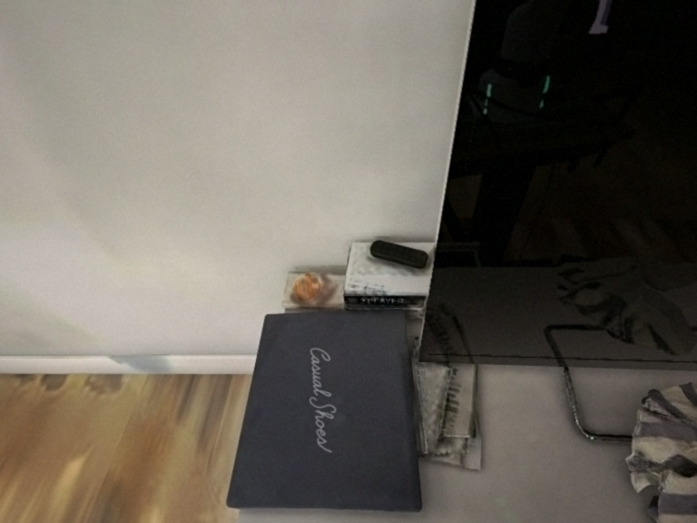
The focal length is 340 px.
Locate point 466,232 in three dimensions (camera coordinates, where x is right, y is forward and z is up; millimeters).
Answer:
(122, 353, 30)

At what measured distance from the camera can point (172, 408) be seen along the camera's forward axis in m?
1.217

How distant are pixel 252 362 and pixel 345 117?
947 mm

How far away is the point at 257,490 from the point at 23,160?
0.662 metres

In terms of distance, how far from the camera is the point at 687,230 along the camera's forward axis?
1.082 feet

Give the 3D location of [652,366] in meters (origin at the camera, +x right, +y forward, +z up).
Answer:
(0.474, 0.534, -0.164)

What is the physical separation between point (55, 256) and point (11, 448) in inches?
35.65

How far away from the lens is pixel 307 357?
0.603 metres

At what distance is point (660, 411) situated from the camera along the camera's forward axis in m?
0.480

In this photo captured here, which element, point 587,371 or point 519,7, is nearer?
point 519,7

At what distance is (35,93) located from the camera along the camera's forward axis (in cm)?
49.1

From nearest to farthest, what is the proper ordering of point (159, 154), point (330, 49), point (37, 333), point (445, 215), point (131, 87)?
point (445, 215) < point (330, 49) < point (131, 87) < point (159, 154) < point (37, 333)

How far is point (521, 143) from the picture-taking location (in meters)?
0.276

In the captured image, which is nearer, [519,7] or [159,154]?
[519,7]

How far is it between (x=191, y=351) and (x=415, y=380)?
89.0cm

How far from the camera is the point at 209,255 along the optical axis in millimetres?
764

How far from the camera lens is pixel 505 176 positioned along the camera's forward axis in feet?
0.984
